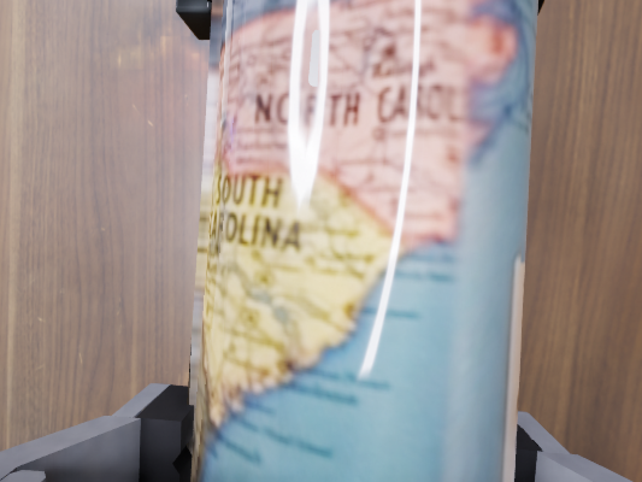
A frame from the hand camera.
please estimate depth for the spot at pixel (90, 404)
around 0.284 m

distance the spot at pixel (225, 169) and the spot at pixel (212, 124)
around 0.018 m

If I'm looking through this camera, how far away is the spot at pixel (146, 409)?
around 0.071 m

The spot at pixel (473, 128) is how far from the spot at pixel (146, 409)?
around 0.081 m

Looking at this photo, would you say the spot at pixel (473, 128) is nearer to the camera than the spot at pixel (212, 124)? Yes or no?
yes

